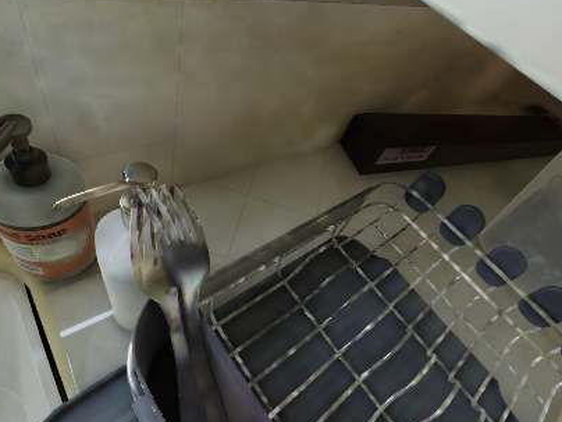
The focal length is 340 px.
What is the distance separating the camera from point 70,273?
1.189 ft

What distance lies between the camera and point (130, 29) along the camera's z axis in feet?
0.918

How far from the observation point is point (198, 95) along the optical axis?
0.370 metres

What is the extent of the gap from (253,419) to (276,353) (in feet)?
0.436

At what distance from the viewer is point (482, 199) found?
66.6 cm

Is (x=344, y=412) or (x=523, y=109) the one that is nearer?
(x=344, y=412)

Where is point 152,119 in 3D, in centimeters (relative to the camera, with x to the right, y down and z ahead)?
(-13.2, -9.6, 36.1)

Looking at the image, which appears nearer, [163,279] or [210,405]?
[163,279]

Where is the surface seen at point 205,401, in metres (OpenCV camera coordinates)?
(-0.053, 0.136, 0.251)

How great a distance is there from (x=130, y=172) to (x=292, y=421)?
0.261 meters

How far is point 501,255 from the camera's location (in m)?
0.382

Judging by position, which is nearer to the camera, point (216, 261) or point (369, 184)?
point (216, 261)

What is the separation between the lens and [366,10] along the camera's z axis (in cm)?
41.1

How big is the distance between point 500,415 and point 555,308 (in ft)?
0.422

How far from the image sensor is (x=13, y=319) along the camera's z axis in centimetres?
37.6

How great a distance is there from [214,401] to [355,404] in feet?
0.518

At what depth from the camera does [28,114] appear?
0.948ft
